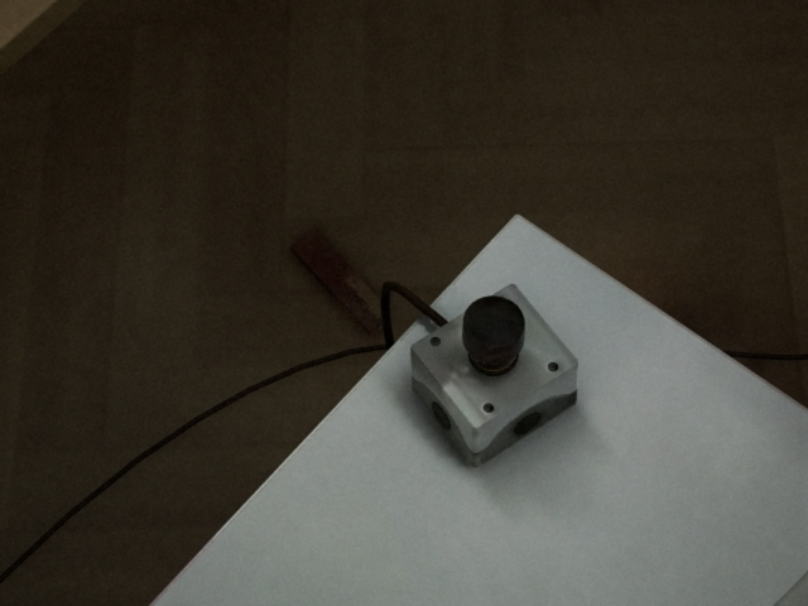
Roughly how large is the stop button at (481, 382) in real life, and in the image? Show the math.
Actual size ~ 9.6 cm
Opposite edges: (433, 417), (554, 332)
Size in pixels = sqrt((554 - 433)**2 + (417 - 332)**2) = 148 px
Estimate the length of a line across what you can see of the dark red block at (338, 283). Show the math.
Actual size ~ 3.7 cm
Opposite edges: (329, 292), (353, 270)
Size in pixels = sqrt((353 - 329)**2 + (292 - 270)**2) = 33 px
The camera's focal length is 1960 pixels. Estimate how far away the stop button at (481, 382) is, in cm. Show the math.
Distance = focal length * actual size / size in pixels = 1960 * 9.6 / 148 = 127.1 cm
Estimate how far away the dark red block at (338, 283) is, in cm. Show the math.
Distance = focal length * actual size / size in pixels = 1960 * 3.7 / 33 = 219.8 cm
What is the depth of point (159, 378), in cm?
209.2
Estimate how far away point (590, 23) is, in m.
2.306
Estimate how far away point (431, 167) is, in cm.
221.4
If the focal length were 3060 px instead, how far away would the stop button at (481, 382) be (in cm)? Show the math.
Distance = focal length * actual size / size in pixels = 3060 * 9.6 / 148 = 198.5 cm
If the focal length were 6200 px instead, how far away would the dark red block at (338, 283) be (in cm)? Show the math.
Distance = focal length * actual size / size in pixels = 6200 * 3.7 / 33 = 695.2 cm
